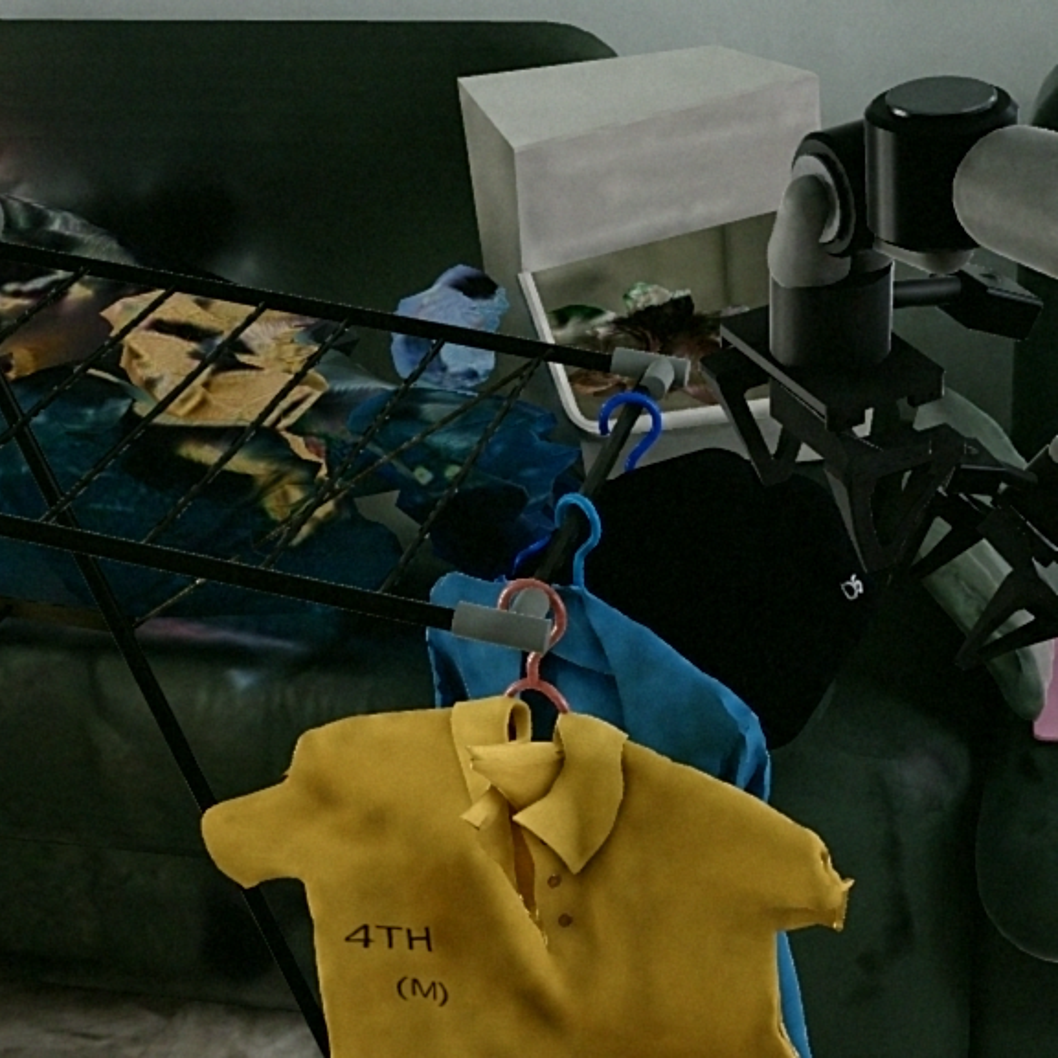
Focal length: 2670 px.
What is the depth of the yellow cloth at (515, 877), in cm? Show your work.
Real size: about 46.9 cm
Opposite edges: (230, 877), (839, 877)
Size in pixels = 839 - 230 = 609 px
Depth = focal length * real size / size in pixels = 2670 * 46.9 / 609 = 205.6 cm
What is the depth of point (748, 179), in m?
2.72
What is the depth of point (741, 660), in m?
2.33
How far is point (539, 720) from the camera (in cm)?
221.3
